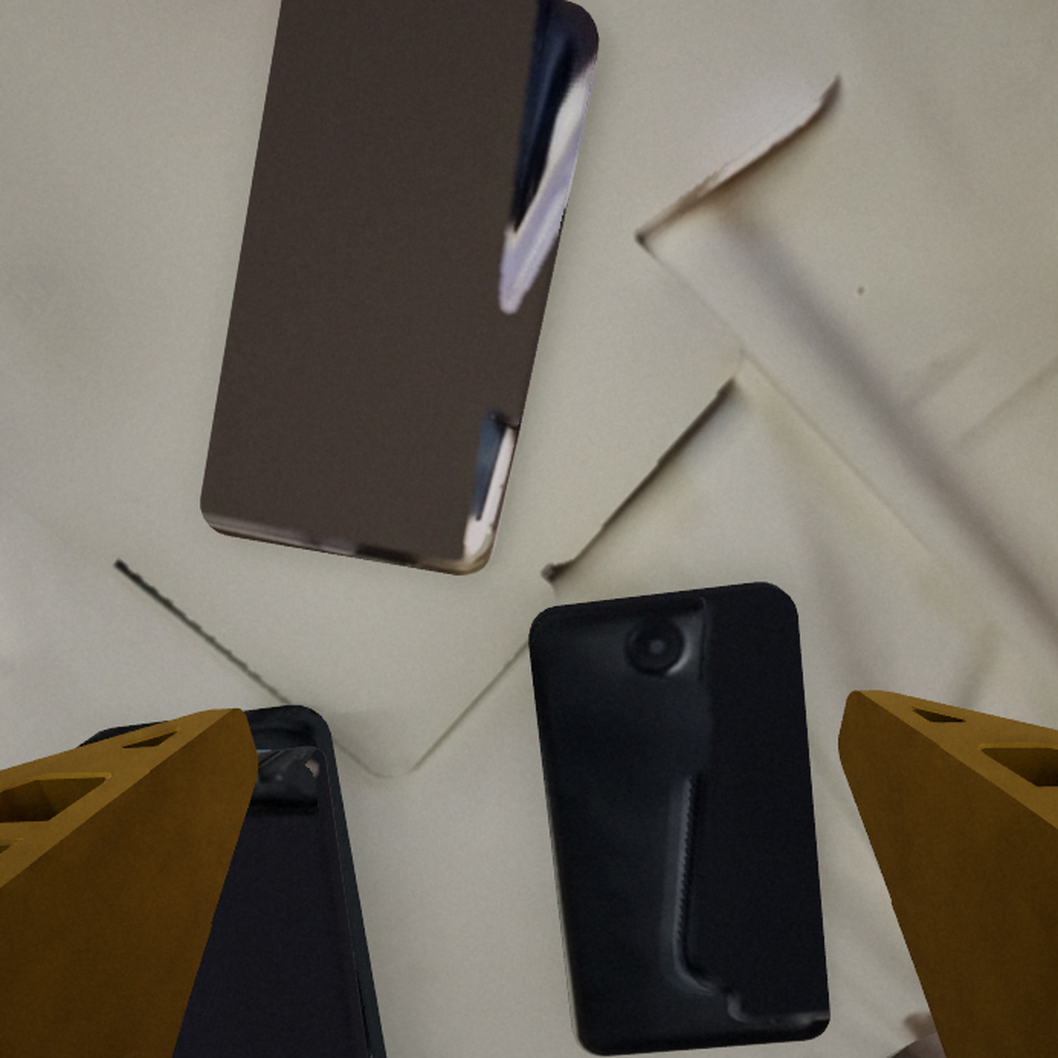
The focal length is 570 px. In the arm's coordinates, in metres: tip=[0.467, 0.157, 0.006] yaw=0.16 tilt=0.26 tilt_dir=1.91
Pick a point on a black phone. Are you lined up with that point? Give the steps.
Black phone: pixel (703, 893)
Spot straight below the gripper: (557, 599)
Error right in the picture ≈ 0.039 m
Error up in the picture ≈ -0.080 m
Picture right, in the arm's axes = (cos(yaw), sin(yaw)) = (cos(0.16), sin(0.16)) = (0.987, 0.159)
Picture up, in the arm's axes = (-sin(yaw), cos(yaw)) = (-0.159, 0.987)
Move = error right × picture right + error up × picture up = 0.039 × (0.987, 0.159) + (-0.080) × (-0.159, 0.987) = (0.051, -0.073) m
Goal = tip + move = (0.467, 0.157) + (0.051, -0.073) = (0.518, 0.084) m
Length of the move = √(0.051² + (-0.073)²) = 0.089 m
Lined up (within 0.02 m)? 0.089 ≥ 0.02, so no
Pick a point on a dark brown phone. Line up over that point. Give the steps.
Dark brown phone: pixel (373, 383)
Spot straight below the gripper: (557, 599)
Error right in the picture ≈ -0.043 m
Error up in the picture ≈ 0.056 m
Picture right, in the arm's axes = (cos(yaw), sin(yaw)) = (cos(0.16), sin(0.16)) = (0.987, 0.159)
Picture up, in the arm's axes = (-sin(yaw), cos(yaw)) = (-0.159, 0.987)
Move = error right × picture right + error up × picture up = -0.043 × (0.987, 0.159) + 0.056 × (-0.159, 0.987) = (-0.051, 0.048) m
Goal = tip + move = (0.467, 0.157) + (-0.051, 0.048) = (0.416, 0.205) m
Length of the move = √((-0.051)² + 0.048²) = 0.070 m
Lined up before the move (within 0.02 m)? 0.070 ≥ 0.02, so no
